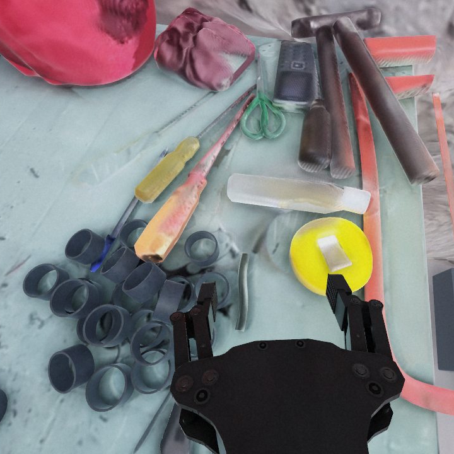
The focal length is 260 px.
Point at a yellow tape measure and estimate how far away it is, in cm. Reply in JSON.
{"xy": [309, 265], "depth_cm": 20.8}
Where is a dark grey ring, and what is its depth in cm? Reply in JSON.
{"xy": [205, 261], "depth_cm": 23.2}
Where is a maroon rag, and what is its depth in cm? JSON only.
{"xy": [185, 55], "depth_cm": 33.1}
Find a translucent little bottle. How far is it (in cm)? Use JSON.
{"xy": [266, 188], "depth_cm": 24.4}
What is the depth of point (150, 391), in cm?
18.8
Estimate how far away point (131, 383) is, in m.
0.197
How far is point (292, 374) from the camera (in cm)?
10.4
